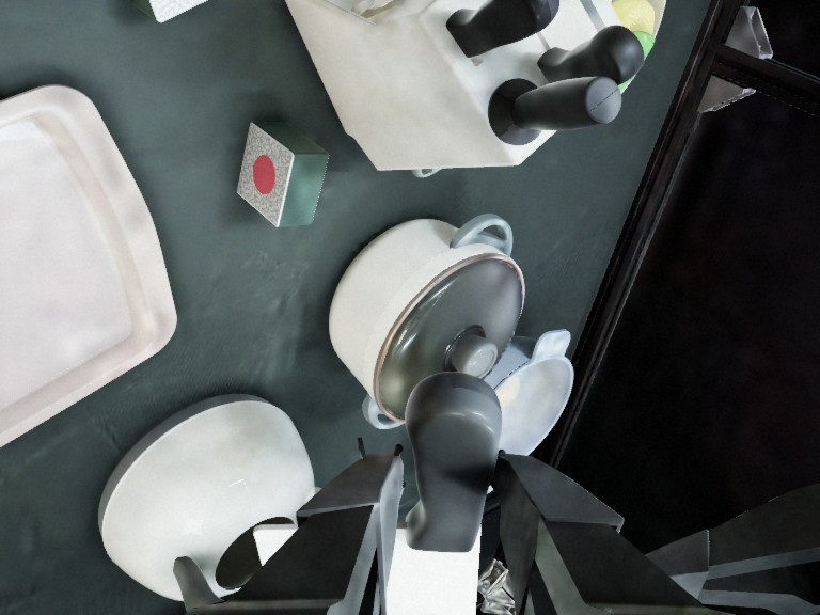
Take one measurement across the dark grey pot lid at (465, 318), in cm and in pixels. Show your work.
True span ~ 11.7 cm
Edge pixels: (385, 415), (513, 261)
Span in pixels = sqrt((513 - 385)**2 + (415 - 261)**2) = 200 px
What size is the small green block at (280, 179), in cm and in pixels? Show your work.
True span ~ 4.8 cm
Edge pixels: (272, 224), (291, 127)
Span in pixels = sqrt((291 - 272)**2 + (224 - 127)**2) = 99 px
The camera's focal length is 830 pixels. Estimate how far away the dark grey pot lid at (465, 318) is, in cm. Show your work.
Depth = focal length * true span / span in pixels = 830 * 11.7 / 200 = 48.6 cm
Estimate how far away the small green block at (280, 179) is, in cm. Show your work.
Depth = focal length * true span / span in pixels = 830 * 4.8 / 99 = 40.2 cm
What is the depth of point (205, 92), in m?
0.365
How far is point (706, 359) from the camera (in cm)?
69.1
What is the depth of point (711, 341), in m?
0.684
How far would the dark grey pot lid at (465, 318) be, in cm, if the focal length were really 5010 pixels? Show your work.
Depth = focal length * true span / span in pixels = 5010 * 11.7 / 200 = 293.1 cm
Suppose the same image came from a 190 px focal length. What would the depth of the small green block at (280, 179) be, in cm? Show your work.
Depth = focal length * true span / span in pixels = 190 * 4.8 / 99 = 9.2 cm
